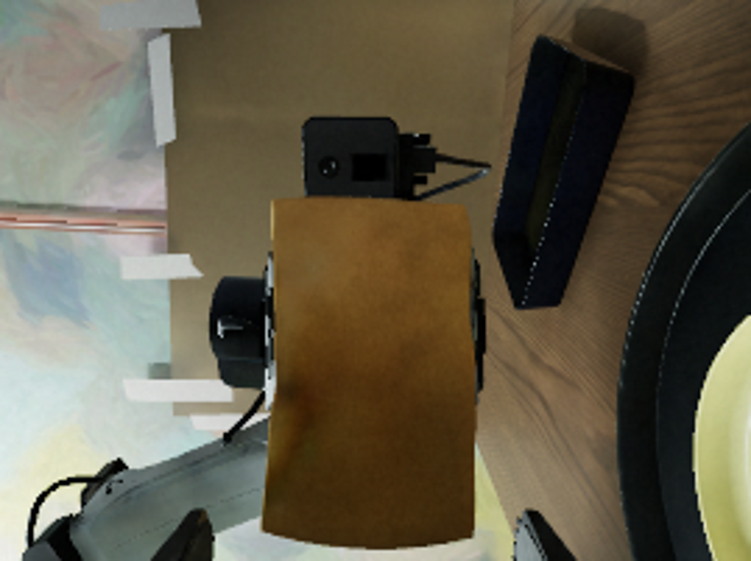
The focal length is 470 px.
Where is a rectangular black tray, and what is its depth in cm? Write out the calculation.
Location: (545, 247)
Edges: (508, 293), (588, 52)
Apparent size = sqrt((588 - 508)^2 + (293 - 52)^2) = 254 px
Actual size ≈ 27.6 cm
Distance = focal length * actual size / apparent size = 470 * 27.6 / 254 = 51.1 cm
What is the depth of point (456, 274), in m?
0.127
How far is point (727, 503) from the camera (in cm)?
25.2
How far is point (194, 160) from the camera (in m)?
0.868
